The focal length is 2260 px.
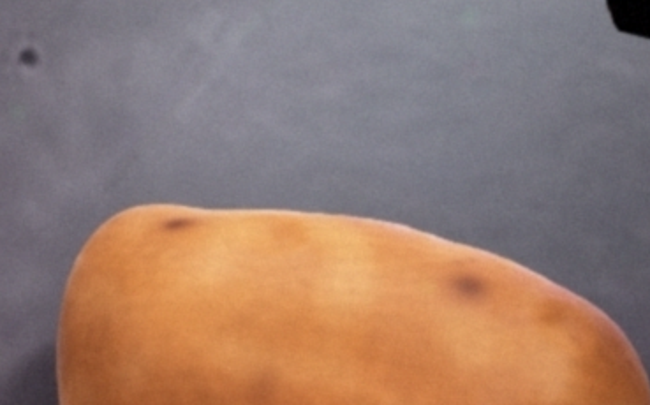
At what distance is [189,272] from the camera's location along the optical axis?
1.138 feet

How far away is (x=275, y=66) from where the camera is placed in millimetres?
446

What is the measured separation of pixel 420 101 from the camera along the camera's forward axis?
44.2 cm

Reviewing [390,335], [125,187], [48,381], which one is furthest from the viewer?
[125,187]

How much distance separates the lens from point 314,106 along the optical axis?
440 millimetres

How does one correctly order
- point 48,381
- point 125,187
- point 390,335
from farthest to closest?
point 125,187
point 48,381
point 390,335

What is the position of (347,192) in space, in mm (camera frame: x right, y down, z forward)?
(4, -2, 427)

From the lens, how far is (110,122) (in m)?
0.434

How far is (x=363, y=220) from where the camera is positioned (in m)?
0.361

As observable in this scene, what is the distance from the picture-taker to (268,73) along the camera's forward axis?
0.444 metres

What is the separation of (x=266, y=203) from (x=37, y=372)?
0.056 metres

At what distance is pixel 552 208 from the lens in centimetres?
42.7

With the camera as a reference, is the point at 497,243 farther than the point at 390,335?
Yes

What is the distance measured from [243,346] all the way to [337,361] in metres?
0.015

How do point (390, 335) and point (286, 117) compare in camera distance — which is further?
point (286, 117)

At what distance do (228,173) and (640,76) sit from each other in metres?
0.086

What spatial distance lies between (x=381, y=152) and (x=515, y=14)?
47mm

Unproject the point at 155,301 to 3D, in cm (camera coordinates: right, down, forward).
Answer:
(-2.6, 1.5, 34.6)

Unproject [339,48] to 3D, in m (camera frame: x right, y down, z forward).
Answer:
(0.003, -0.031, 0.450)

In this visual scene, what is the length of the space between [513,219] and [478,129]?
23mm

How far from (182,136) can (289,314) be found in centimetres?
9.9

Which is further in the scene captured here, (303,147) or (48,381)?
(303,147)

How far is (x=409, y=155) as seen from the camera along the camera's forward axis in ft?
1.422
